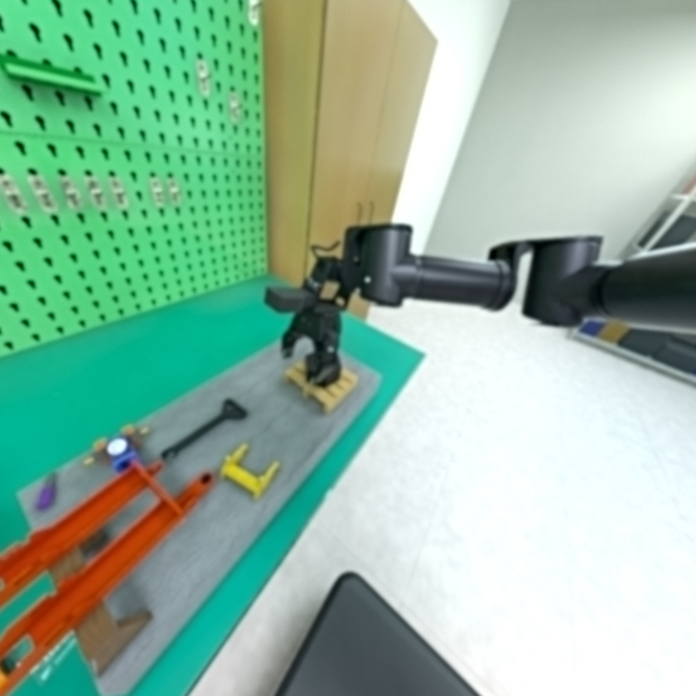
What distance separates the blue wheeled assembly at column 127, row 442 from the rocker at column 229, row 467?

6.6 inches

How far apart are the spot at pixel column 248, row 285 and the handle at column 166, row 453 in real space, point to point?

33.9 inches

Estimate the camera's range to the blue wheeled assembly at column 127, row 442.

16.2 inches

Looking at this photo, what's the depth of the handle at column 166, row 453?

17.5 inches

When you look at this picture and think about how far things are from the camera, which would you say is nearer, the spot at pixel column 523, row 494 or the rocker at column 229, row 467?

The rocker at column 229, row 467

